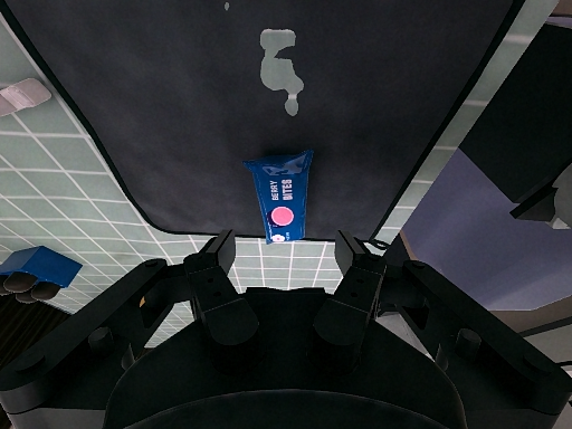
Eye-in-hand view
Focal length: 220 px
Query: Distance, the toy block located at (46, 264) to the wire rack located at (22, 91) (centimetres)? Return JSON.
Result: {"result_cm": 28.4}
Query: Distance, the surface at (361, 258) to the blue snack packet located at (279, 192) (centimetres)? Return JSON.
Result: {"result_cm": 10.1}
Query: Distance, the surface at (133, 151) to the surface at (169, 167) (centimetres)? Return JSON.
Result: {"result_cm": 3.0}
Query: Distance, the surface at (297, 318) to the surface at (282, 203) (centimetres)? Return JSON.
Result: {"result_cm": 13.4}
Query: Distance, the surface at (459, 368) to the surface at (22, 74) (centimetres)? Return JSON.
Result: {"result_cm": 28.6}
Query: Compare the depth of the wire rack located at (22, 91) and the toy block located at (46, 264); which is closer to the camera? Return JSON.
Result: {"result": "wire rack"}
